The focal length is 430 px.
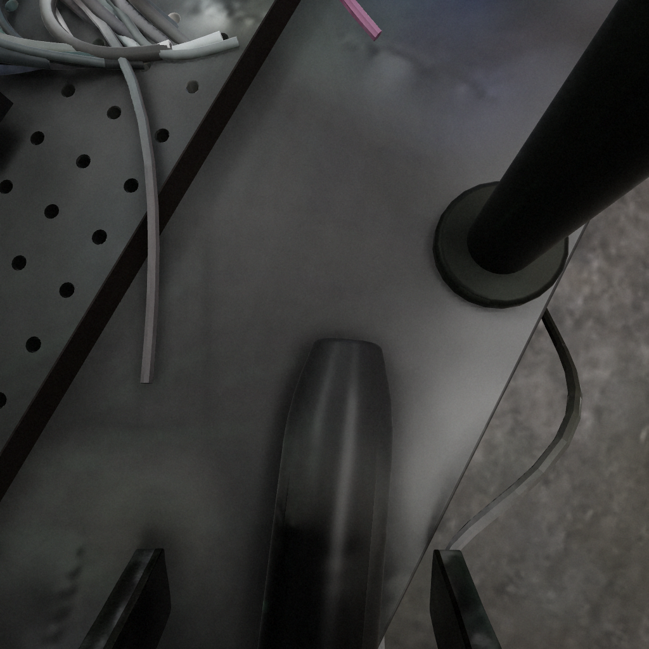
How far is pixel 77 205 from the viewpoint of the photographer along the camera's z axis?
18.0 cm

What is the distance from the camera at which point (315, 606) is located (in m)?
0.12

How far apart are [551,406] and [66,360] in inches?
37.97

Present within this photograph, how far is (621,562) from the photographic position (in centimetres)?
85.3

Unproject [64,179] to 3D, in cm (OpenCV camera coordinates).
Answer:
(-11.1, -6.2, 18.2)

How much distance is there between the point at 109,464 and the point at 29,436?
0.113 feet

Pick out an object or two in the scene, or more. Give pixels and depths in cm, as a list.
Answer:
- black cylinder (316,593): 12.6 cm

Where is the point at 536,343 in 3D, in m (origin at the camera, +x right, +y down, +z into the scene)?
(0.470, 0.041, 0.944)

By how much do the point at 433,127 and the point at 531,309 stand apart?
9.0 cm

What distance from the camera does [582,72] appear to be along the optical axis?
0.08 metres

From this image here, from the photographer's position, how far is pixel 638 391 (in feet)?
2.98

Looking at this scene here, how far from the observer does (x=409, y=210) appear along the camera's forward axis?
0.18 meters

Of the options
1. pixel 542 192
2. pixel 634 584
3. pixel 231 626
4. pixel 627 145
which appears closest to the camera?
pixel 627 145

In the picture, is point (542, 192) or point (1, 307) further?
point (1, 307)

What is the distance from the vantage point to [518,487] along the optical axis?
13.2 centimetres

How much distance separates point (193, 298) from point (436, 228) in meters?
0.11

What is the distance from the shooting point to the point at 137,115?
178 millimetres

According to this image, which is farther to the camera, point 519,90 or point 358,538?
point 519,90
